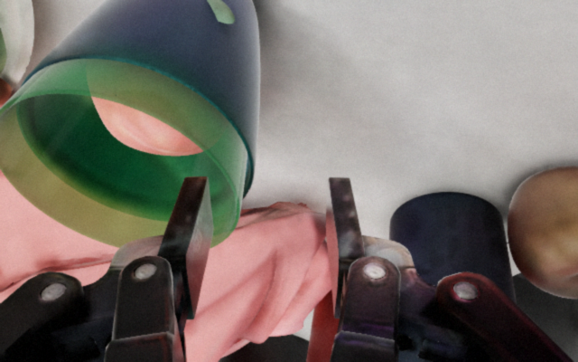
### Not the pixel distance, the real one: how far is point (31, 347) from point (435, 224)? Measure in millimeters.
219 millimeters.

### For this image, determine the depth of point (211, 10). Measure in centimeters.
16.4 centimeters.

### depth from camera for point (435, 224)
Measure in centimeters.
27.1 centimeters.

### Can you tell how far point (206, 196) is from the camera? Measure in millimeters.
143 millimeters.

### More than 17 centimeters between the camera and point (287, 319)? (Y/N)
Y.

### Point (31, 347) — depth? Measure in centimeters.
9.6 centimeters.

